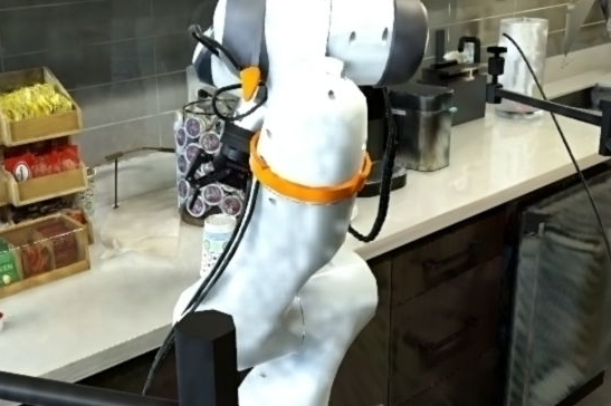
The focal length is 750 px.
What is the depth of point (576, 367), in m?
2.316
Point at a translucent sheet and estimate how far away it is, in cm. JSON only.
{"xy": [124, 232], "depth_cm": 172.2}
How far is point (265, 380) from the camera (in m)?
0.891
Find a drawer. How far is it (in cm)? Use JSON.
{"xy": [417, 353], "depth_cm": 185.4}
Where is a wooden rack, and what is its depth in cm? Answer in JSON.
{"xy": [21, 142], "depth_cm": 152.6}
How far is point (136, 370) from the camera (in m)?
1.329
